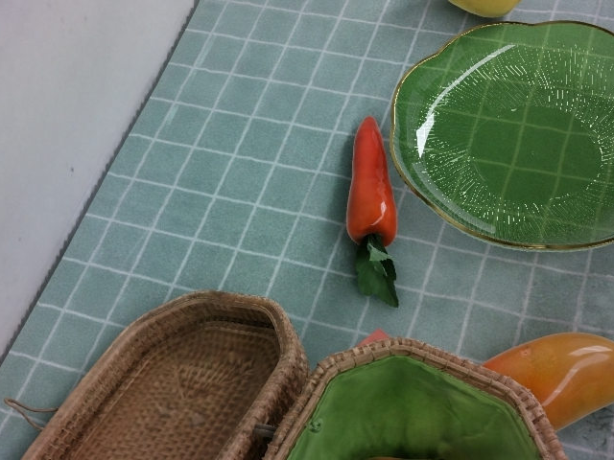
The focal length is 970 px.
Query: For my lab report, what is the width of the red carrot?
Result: About 4.1 cm across.
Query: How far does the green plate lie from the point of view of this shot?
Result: 86.8 cm from the camera.
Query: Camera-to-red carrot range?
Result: It's about 78.6 cm away.
